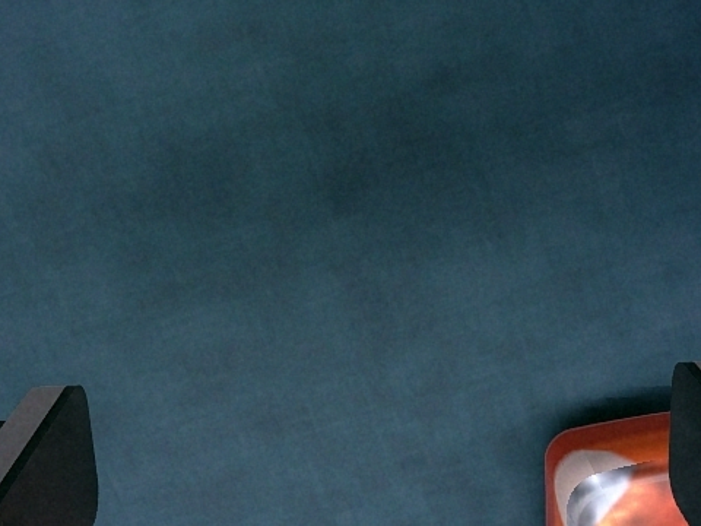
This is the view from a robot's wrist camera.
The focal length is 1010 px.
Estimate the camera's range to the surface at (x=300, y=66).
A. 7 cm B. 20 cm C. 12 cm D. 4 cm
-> B
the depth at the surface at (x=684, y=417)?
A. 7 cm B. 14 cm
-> B
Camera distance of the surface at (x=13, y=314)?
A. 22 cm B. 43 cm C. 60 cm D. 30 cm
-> A
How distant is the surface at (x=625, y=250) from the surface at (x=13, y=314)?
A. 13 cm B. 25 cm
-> A
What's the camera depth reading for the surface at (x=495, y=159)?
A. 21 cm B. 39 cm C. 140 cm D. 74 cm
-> A
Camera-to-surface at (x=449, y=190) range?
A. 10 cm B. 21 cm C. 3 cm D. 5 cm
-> B
